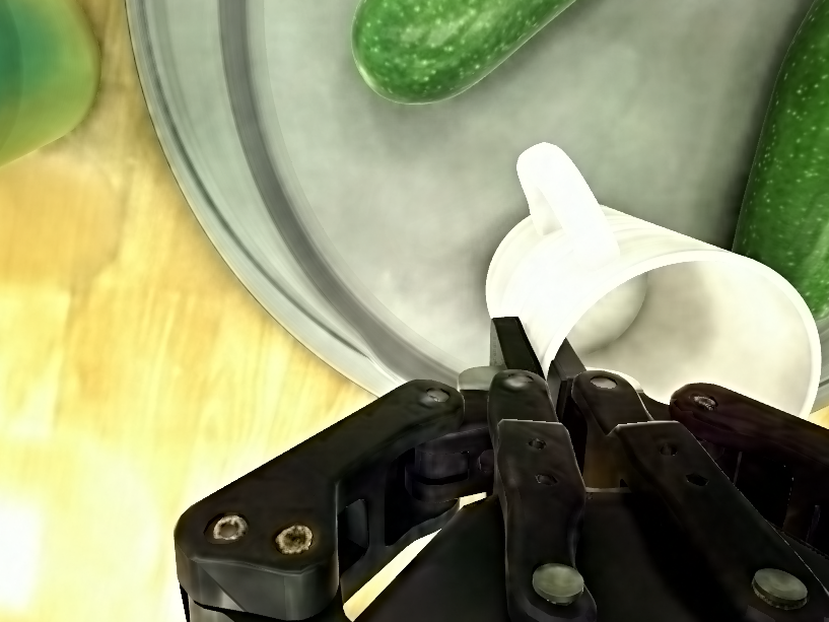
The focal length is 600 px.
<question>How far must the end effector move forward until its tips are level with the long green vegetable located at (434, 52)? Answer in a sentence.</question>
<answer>The approach depth from the fingertips to the long green vegetable located at (434, 52) is about 1.9 cm.</answer>
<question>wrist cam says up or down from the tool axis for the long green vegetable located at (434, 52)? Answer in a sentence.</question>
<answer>From the wrist cam's viewpoint, getting the tool on the long green vegetable located at (434, 52) means going up.</answer>
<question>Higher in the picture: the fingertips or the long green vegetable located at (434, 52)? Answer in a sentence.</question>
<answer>The long green vegetable located at (434, 52) is higher in the picture.</answer>
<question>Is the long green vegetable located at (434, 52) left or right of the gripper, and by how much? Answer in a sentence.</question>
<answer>Measured left/right from the fingertips, the long green vegetable located at (434, 52) sits 2.6 cm to the left.</answer>
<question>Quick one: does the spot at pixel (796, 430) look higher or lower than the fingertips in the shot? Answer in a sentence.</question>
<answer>The spot at pixel (796, 430) is lower in the shot.</answer>
